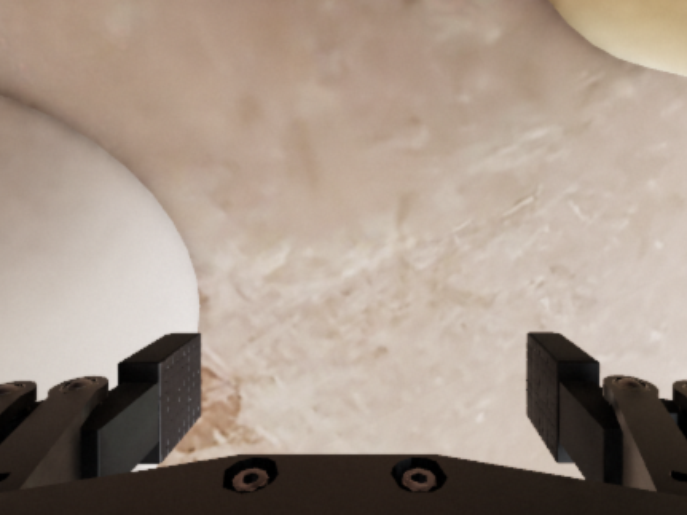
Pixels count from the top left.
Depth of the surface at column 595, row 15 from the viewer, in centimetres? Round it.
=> 17 centimetres
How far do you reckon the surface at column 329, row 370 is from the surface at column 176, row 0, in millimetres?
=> 232 millimetres
